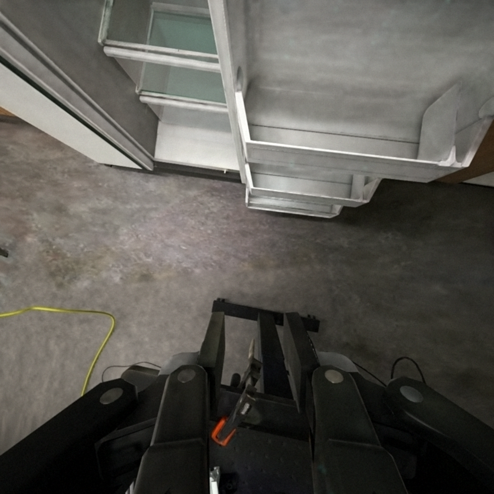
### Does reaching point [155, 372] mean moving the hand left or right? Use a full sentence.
From the hand's current position, point [155, 372] is to the left.

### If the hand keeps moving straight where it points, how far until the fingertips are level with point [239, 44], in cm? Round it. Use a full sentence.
Depth-wise, along the approach, point [239, 44] lies in front of the fingers by 30 cm.

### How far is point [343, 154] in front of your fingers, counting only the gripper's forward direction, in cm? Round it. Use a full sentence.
The remaining forward travel before the fingers are even with point [343, 154] is 31 cm.

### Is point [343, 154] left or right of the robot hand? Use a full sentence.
To line up with point [343, 154], the gripper must shift right.

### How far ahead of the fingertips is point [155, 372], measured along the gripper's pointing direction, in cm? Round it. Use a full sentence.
Along where the gripper points, the separation between its tips and point [155, 372] is 25 cm.

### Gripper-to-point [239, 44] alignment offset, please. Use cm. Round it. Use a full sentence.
Aiming the tool tip at point [239, 44] without moving forward requires 2 cm to the left and 29 cm up.

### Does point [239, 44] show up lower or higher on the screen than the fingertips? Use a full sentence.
Point [239, 44] is higher in the photo.

